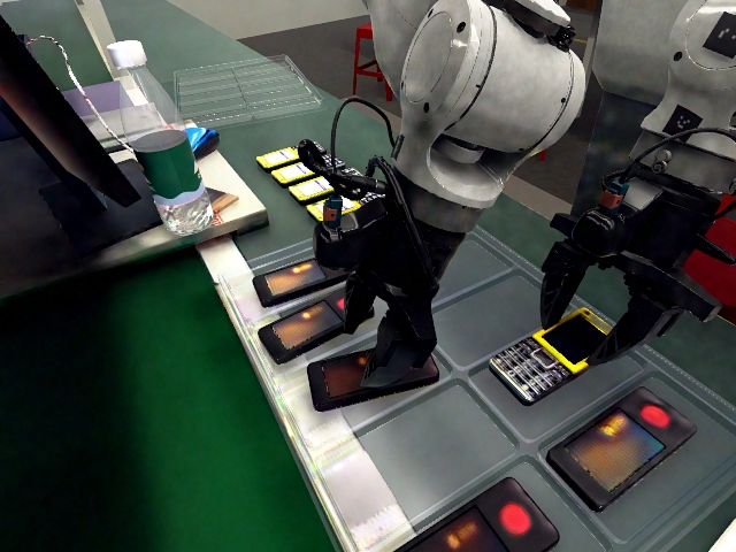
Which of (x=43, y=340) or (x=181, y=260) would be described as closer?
(x=43, y=340)

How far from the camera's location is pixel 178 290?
592 mm

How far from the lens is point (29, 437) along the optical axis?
0.435 m

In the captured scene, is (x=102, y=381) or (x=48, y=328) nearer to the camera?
(x=102, y=381)

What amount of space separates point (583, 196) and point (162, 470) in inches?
24.15

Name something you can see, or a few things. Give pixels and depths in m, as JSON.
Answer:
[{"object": "clear water bottle", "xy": [162, 138], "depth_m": 0.524}, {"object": "black monitor", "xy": [92, 215], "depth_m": 0.658}, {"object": "empty clear tray", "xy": [271, 89], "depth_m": 1.167}]

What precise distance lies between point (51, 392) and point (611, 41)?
0.726 metres

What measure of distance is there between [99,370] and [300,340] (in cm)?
23.1

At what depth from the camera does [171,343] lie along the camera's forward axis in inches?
20.45

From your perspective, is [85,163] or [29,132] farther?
[29,132]

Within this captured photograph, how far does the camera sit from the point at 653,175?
0.357 m

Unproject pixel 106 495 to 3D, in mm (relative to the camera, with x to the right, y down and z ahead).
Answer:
(-229, 191, 387)

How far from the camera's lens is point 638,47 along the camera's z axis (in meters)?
0.473

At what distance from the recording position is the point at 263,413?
440 mm

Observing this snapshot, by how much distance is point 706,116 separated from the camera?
291 mm

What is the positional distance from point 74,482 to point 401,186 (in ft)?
1.279

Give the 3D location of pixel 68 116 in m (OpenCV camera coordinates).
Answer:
(-0.293, -0.156, 0.432)

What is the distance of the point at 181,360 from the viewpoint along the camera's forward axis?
499 mm
